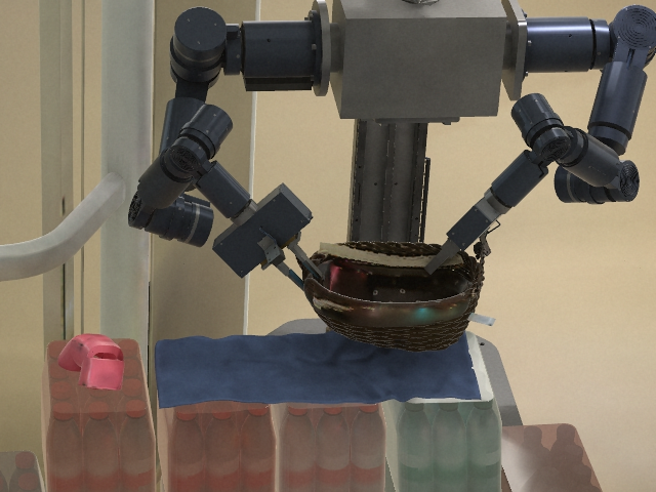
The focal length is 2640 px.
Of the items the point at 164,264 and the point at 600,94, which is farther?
the point at 164,264

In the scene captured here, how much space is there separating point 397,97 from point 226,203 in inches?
20.01

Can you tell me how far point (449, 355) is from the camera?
4.544 meters

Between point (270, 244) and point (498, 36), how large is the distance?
62.4 cm

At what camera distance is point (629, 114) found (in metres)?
4.728

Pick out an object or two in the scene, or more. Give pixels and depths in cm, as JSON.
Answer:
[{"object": "folded pink towel", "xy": [92, 369], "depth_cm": 438.7}, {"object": "blue towel", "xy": [323, 372], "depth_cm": 447.2}]

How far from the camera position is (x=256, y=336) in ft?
14.995

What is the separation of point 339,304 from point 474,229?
0.261 meters

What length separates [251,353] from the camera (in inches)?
177.76

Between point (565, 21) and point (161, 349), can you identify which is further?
point (565, 21)

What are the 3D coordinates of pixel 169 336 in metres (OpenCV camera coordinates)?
(-0.323, 0.185, 5.387)

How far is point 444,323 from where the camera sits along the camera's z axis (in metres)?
4.431

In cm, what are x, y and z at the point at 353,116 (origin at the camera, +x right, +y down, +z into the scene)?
(4.6, -23.5, 478.9)

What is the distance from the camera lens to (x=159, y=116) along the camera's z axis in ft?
16.567

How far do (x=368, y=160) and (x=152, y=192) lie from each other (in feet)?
2.416

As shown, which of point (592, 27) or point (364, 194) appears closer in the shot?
point (592, 27)

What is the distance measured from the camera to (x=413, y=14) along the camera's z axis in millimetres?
4712

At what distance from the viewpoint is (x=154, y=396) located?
5.388 meters
